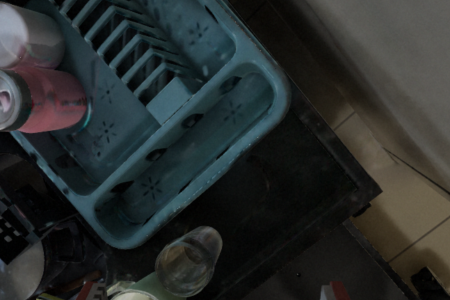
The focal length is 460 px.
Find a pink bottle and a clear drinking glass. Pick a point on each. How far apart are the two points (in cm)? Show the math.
Pink bottle: pixel (29, 106), depth: about 53.9 cm
Clear drinking glass: pixel (205, 243), depth: about 57.5 cm
Offset across the image: about 26.5 cm
Depth offset = 57.5 - 53.9 = 3.6 cm
Total distance = sqrt(offset across the image^2 + depth offset^2) = sqrt(26.5^2 + 3.6^2) = 26.7 cm
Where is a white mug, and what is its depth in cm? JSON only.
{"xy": [7, 29], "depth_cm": 56.9}
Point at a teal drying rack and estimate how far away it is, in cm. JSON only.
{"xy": [218, 56], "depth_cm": 60.9}
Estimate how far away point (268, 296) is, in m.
1.282
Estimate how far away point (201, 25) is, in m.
0.606
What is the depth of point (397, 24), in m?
0.272
